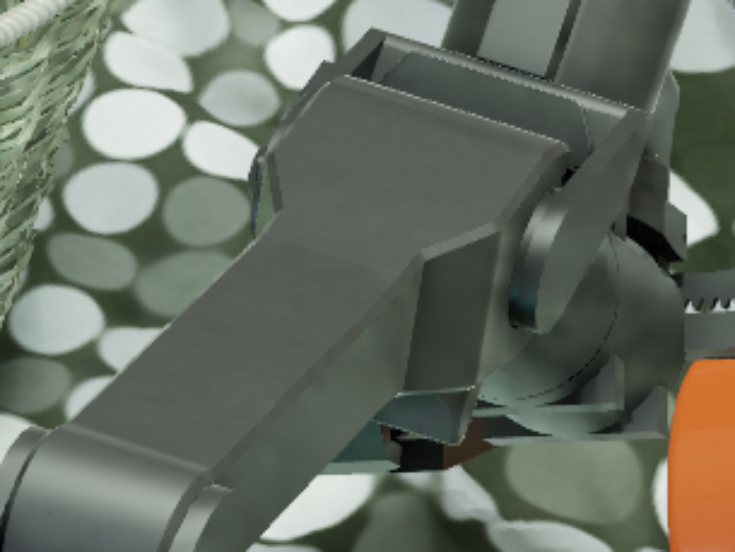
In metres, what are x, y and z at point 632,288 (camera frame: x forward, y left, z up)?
(1.758, -0.068, -0.003)

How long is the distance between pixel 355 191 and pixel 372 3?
1.827ft

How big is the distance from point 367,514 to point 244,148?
183 mm

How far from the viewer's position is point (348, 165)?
163.2 cm

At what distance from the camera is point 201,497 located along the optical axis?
4.899 feet

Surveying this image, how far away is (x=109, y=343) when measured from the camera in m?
2.072

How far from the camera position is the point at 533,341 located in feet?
5.604

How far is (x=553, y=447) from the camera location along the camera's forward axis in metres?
2.036

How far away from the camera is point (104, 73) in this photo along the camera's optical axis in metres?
2.152

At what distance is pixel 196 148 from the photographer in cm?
212.9

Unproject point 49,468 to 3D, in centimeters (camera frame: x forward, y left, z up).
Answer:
(149.6, 7.0, -4.2)

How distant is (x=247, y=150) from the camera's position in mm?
2140

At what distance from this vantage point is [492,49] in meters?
1.700

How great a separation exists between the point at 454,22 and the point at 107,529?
0.909 feet

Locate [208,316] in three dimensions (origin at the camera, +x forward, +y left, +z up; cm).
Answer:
(156.7, 3.6, -0.9)
